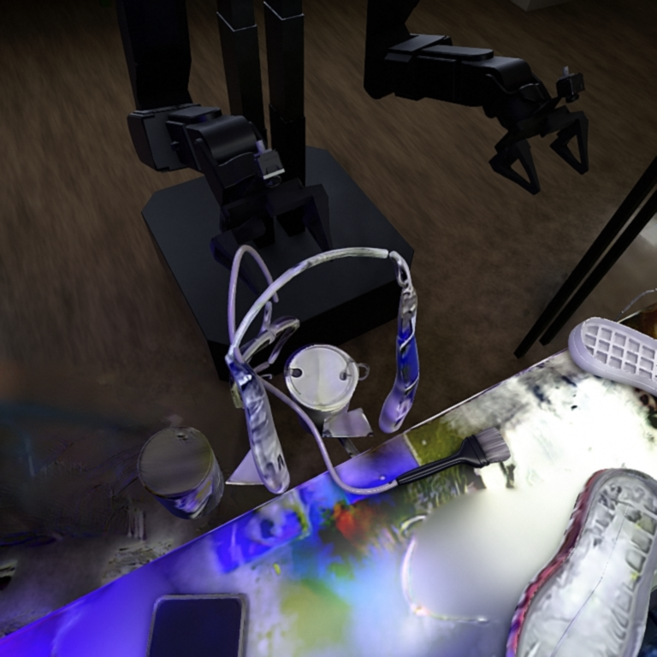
The photo places the point at (650, 180) at a depth of 89 cm.
The photo places the hose located at (336, 254) at a depth of 38 cm.
The photo places the point at (217, 650) at a depth of 41 cm.
